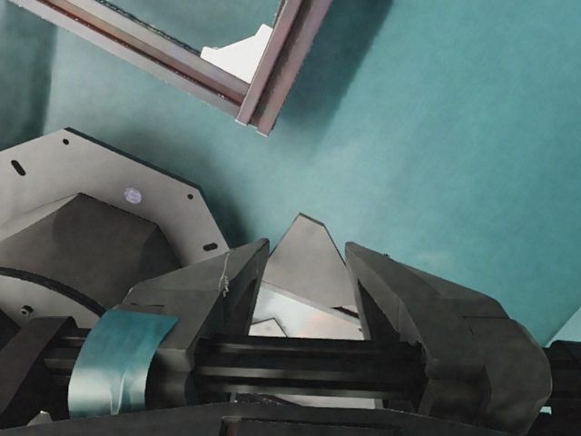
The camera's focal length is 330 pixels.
Query: How far away does the spot at x=83, y=340 sit from the point where this was shot in inches? Round it. Leave out the unit.
Result: 3
Query: What's the camera depth reading for the spot at x=471, y=234 in inches? Round it. Leave out the unit.
Result: 10
Query: I'd like the distance from the camera to the spot at x=530, y=336. Measure in inches. Round it. Leave out the unit.
Result: 3
